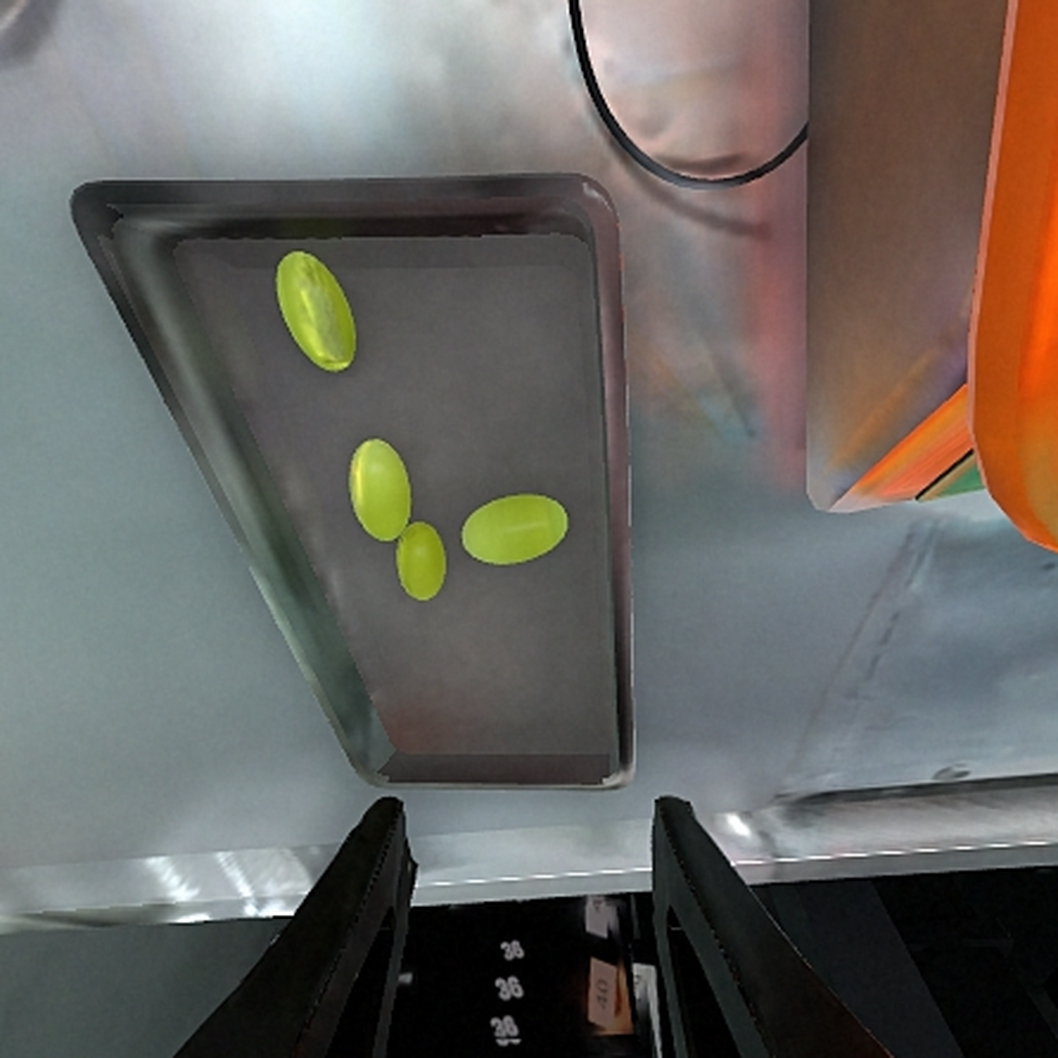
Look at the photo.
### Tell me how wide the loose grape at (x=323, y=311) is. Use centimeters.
1.7 cm

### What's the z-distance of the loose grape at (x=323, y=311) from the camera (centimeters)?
14.1 cm

